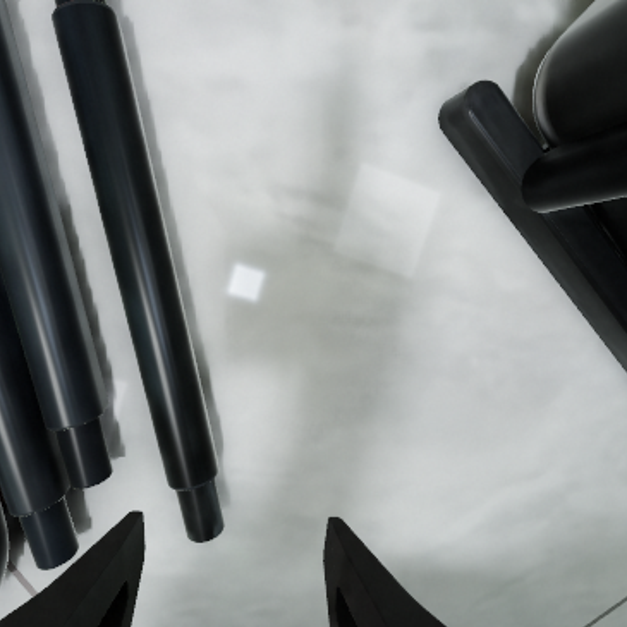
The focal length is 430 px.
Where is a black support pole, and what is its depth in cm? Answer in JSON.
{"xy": [152, 303], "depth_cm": 20.1}
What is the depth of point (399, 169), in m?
0.240
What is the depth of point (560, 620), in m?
0.311
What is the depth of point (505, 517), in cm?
28.9
